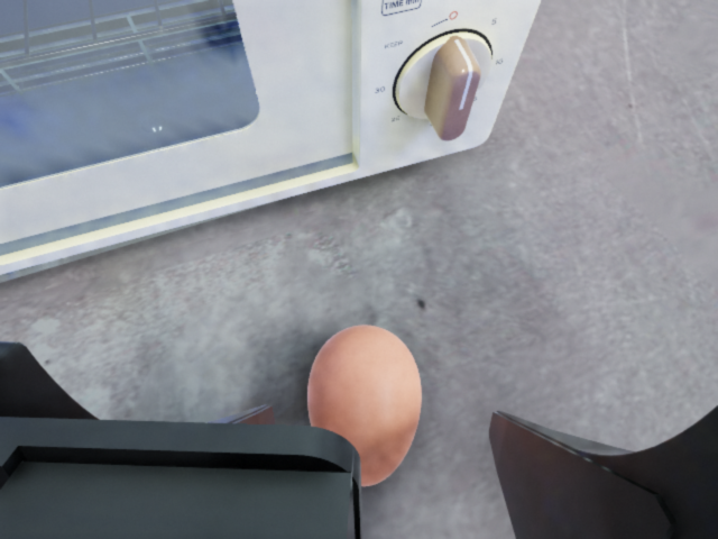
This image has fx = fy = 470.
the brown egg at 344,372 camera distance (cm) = 15.9
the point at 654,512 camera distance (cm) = 6.8
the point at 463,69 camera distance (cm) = 14.8
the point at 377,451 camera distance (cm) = 15.4
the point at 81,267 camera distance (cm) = 22.1
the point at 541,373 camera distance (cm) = 20.1
